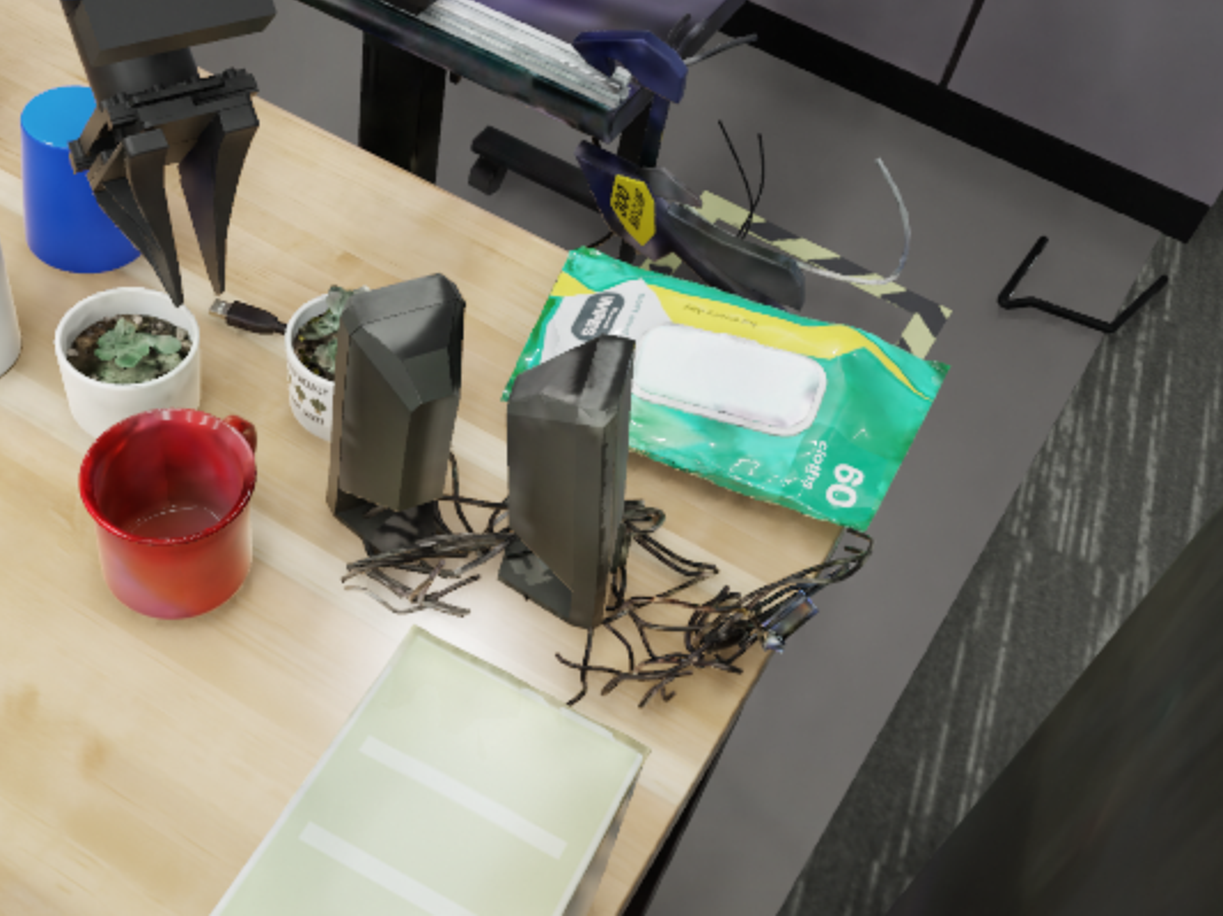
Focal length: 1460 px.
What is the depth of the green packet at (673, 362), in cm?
91.7
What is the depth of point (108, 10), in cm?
68.4
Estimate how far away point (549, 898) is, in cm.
55.3
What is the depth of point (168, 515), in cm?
82.7
